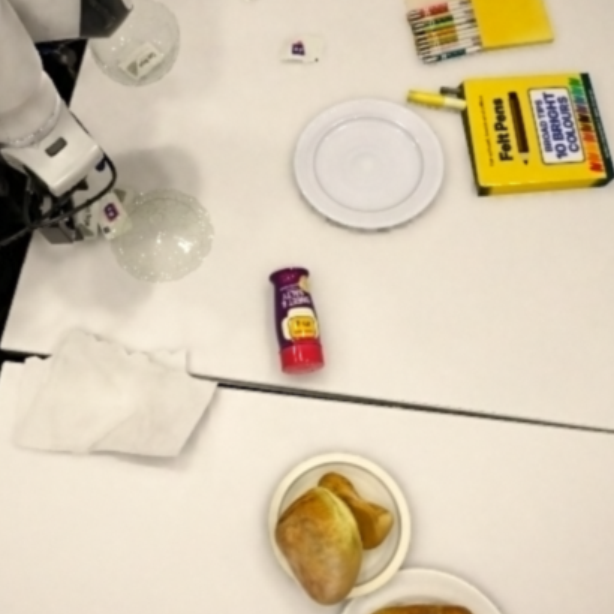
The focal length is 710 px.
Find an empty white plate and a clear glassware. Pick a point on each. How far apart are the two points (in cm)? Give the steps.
Empty white plate: at (339, 157), depth ≈ 92.0 cm
Clear glassware: at (157, 252), depth ≈ 86.2 cm
Offset in the image plane ≈ 25.9 cm
Depth offset = 92.0 - 86.2 = 5.8 cm
Straight-line distance = √(offset in the image plane² + depth offset²) = √(25.9² + 5.8²) = 26.5 cm
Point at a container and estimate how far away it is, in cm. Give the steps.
Position in the image: (294, 294)
Edge pixels: (286, 265), (299, 344)
Size in the image = √((299 - 286)² + (344 - 265)²) = 80 px
Real size ≈ 9.6 cm
Depth = focal length × real size / size in the image = 710 × 9.6 / 80 = 85.2 cm
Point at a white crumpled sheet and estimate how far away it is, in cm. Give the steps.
Position in the image: (101, 405)
Edge pixels: (22, 382), (202, 413)
Size in the image = √((202 - 22)² + (413 - 382)²) = 183 px
Real size ≈ 22.1 cm
Depth = focal length × real size / size in the image = 710 × 22.1 / 183 = 85.7 cm
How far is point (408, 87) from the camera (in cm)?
95.4
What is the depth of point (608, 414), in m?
0.787
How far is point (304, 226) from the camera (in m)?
0.889
